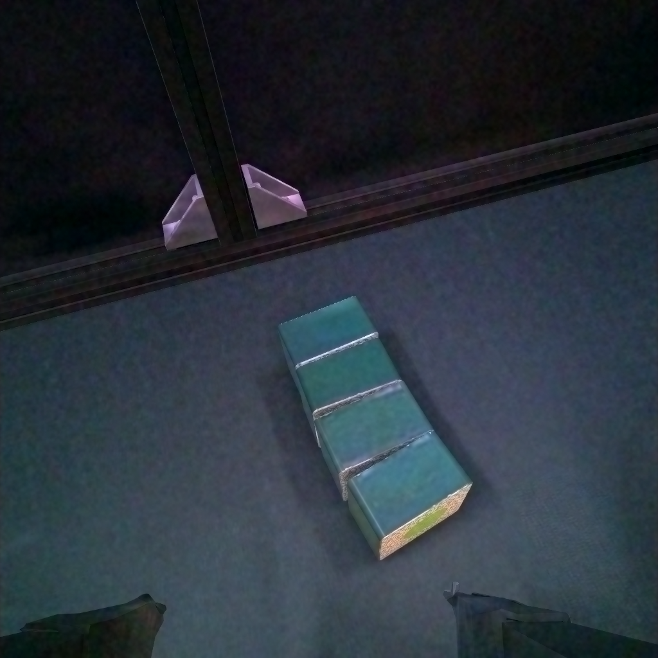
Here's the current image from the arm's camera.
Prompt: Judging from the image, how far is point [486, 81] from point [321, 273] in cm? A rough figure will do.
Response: 13 centimeters

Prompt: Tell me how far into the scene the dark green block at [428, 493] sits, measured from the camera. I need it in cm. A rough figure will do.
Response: 16 centimeters

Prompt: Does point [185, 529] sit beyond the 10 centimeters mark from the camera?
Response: yes

